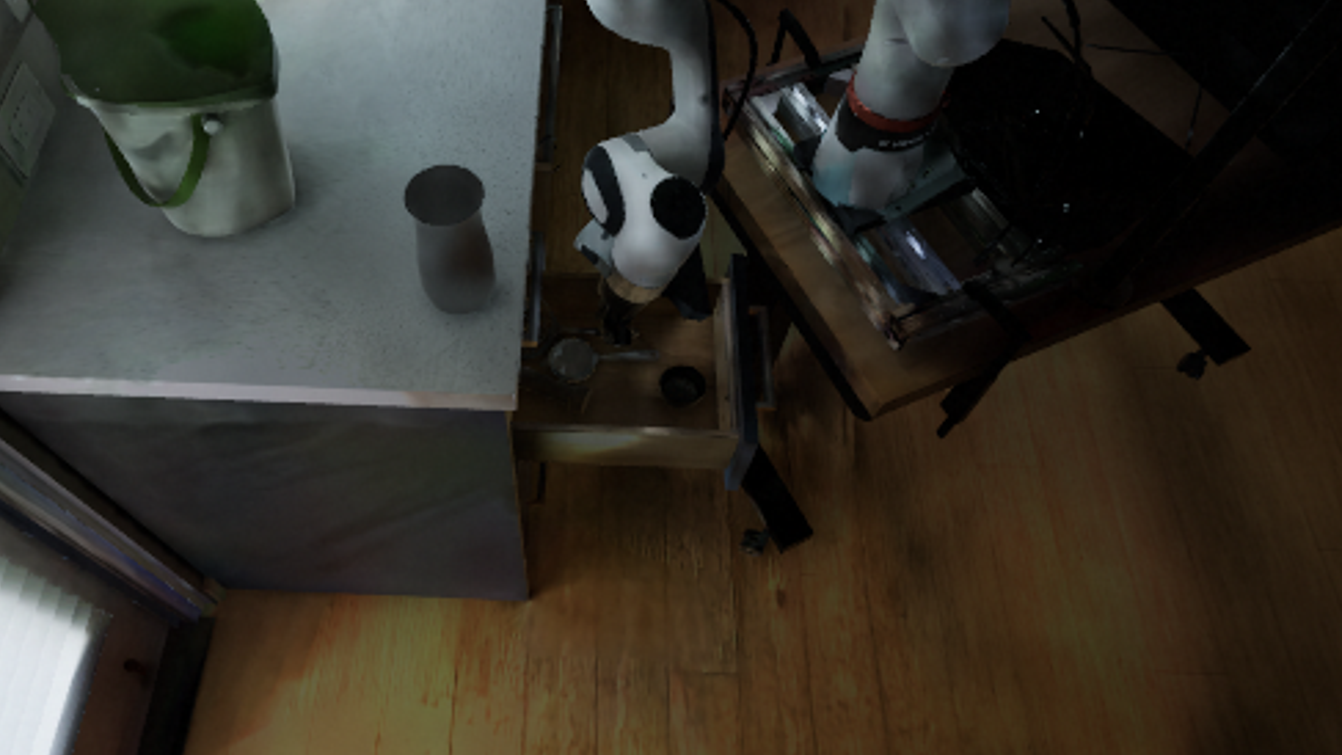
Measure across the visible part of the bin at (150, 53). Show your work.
True size ≈ 18.8 cm
Edge pixels: (98, 118), (277, 47)
Size in the image = √((277 - 98)² + (118 - 47)²) = 193 px
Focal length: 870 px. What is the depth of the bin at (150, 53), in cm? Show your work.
Depth = focal length · true size / size in the image = 870 · 18.8 / 193 = 84.7 cm
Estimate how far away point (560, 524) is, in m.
1.837
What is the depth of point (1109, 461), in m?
1.911
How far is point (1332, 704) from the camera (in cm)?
167.0
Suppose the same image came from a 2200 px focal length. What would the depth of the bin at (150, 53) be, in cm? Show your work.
Depth = focal length · true size / size in the image = 2200 · 18.8 / 193 = 214.3 cm
